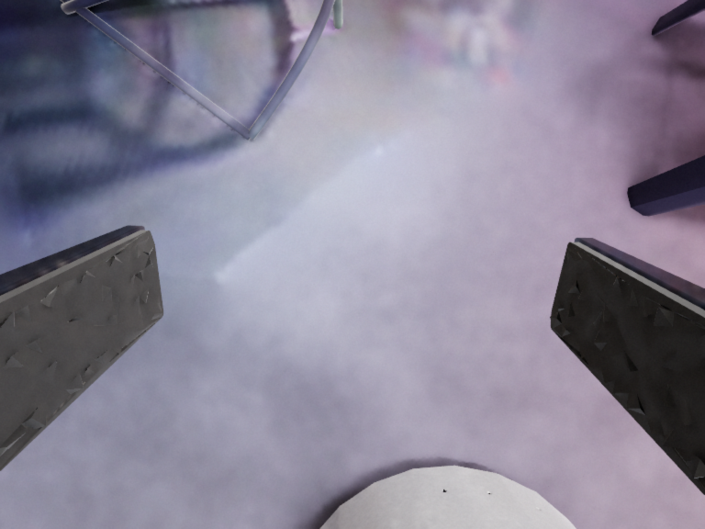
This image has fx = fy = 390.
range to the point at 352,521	54.8 centimetres
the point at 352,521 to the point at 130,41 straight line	82.9 centimetres
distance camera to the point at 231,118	64.9 centimetres
